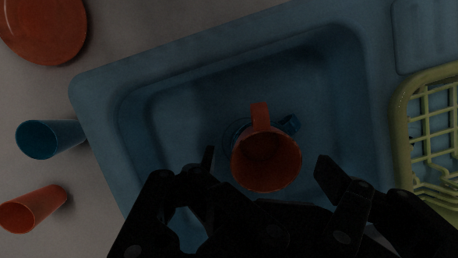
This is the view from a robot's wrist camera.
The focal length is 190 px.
Which way and how far, horizontally and vertically, to line the fingers up with the orange cup at pixel (273, 155) in mm?
Answer:
15 to the right, 14 down
What is the two-direction offset between the gripper axis and the spot at pixel (66, 74) in mm?
Answer:
226 to the left, 60 up
the blue cup at pixel (48, 146) less than 400 mm from the end effector fingertips
Answer yes or no.
Answer:
yes
How far away along the pointing direction is the orange cup at pixel (273, 155) from the gripper fingertips in mm? Just the number.
Answer:
22
Left or right of the claw is the spot at pixel (66, 143)?
Answer:
left
Distance from the jaw tips to the spot at pixel (66, 74) along the approach axis in mm? Just the number.
Answer:
79
